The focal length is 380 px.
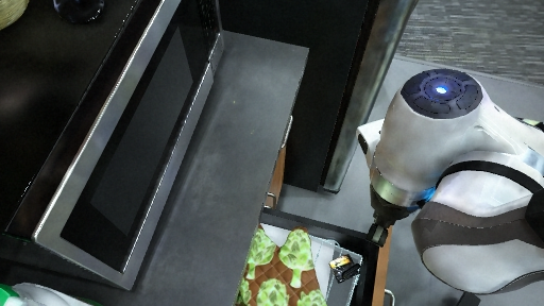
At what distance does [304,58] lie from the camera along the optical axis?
87.6cm

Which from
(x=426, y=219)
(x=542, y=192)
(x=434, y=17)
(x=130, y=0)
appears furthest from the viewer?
(x=434, y=17)

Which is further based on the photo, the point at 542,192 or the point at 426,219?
the point at 426,219

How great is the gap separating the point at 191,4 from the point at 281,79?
0.285 metres

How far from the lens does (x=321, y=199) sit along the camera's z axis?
1.618 metres

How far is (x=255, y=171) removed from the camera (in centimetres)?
73.6

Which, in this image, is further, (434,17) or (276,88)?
(434,17)

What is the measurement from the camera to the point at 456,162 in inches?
15.04

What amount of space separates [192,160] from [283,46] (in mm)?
357

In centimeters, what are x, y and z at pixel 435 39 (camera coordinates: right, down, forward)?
(89.4, -62.0, 207.3)

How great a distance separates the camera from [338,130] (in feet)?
3.860

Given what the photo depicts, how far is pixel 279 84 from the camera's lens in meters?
0.839

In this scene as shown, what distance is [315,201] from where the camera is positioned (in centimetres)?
161.3

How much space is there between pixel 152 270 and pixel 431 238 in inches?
18.87

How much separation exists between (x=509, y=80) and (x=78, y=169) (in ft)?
6.999

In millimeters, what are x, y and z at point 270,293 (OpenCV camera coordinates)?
(-3, 259, 696)

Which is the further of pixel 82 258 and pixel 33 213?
pixel 82 258

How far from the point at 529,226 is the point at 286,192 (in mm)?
1376

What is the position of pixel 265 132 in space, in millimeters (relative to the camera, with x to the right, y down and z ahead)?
(-14, -43, 779)

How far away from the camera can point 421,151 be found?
37.7 centimetres

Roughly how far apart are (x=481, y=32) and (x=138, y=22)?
215.6cm

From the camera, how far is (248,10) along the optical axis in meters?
0.852

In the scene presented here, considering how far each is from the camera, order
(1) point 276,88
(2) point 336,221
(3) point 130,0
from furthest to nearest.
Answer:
(2) point 336,221 > (1) point 276,88 > (3) point 130,0
